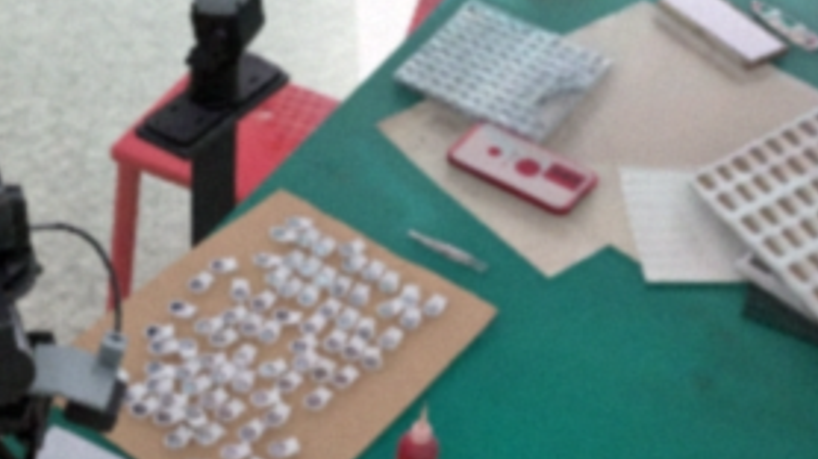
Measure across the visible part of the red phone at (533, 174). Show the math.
Actual size ≈ 16.5 cm
Endpoints: (459, 139), (582, 197)
Size in pixels = √((582 - 459)² + (197 - 139)²) = 136 px
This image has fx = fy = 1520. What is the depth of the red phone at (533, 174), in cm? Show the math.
Depth = focal length × actual size / size in pixels = 1520 × 16.5 / 136 = 184.4 cm
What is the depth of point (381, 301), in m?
1.651
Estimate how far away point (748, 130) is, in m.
1.858
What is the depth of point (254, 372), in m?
1.562
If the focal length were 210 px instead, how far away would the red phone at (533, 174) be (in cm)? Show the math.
Depth = focal length × actual size / size in pixels = 210 × 16.5 / 136 = 25.5 cm
